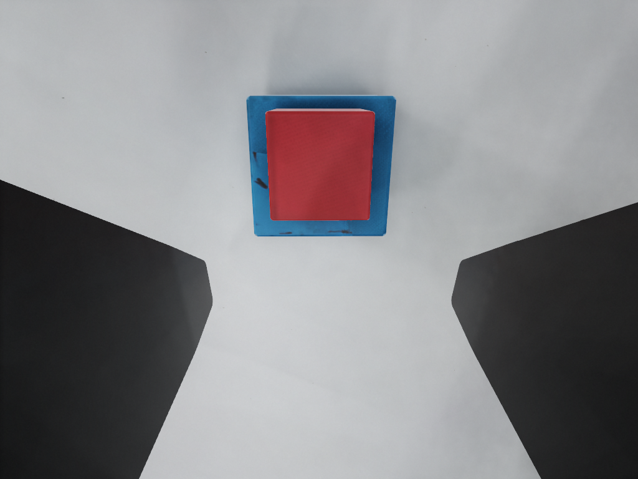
[request] Is the spot at pixel 65,73 nearer the camera than the red block @ 321,174, or is it the reverse? Format: JSON
[reply] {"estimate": "red block @ 321,174"}
[request] Is the gap between the camera and the spot at pixel 4,390 smaller than 0.07 m? Format: JSON
[reply] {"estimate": true}
[request] Tell me how far it is between the red block @ 321,174 and the spot at pixel 4,390. Give it in metres. Format: JSON
[reply] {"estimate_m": 0.082}
[request] Along the viewing direction, how far away is the spot at pixel 113,95, in metres? Format: JSON
[reply] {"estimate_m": 0.166}
[request] how far is the spot at pixel 541,162 from the spot at pixel 65,73 in real life
Give it in metres. Format: JSON
[reply] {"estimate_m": 0.222}
